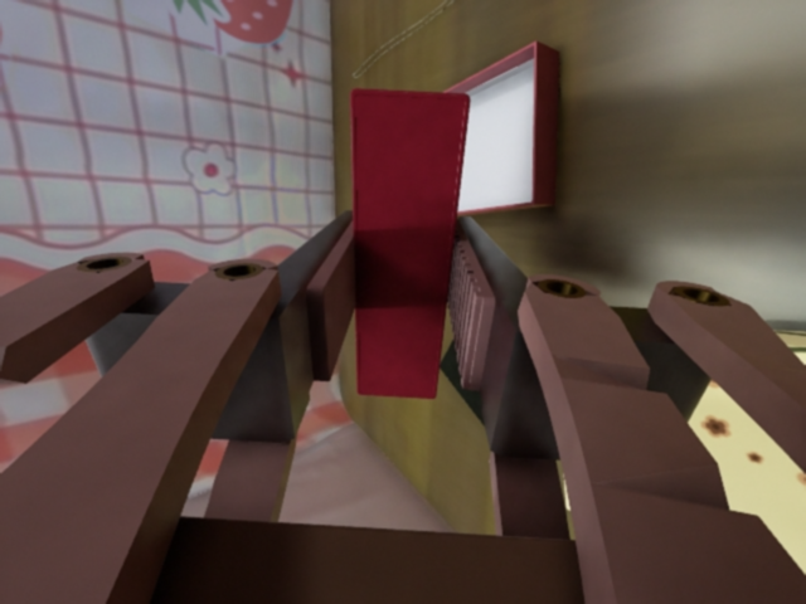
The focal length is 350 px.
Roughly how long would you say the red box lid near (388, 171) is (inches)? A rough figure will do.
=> Maybe 3 inches.
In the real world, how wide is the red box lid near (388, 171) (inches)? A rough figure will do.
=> Maybe 1 inch.
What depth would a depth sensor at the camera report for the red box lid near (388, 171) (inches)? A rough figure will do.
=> 3 inches or so.
